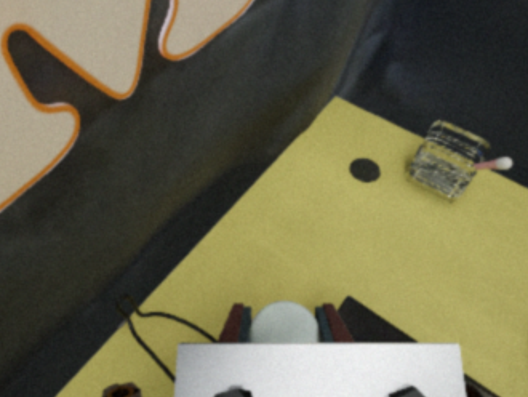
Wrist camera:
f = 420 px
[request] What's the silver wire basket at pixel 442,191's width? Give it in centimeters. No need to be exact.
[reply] 11 cm.
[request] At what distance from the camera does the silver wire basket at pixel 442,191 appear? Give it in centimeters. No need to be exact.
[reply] 77 cm.
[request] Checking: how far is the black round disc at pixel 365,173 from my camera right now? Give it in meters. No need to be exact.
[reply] 0.79 m.
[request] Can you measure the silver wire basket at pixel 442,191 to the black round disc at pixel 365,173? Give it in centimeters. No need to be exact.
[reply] 14 cm.
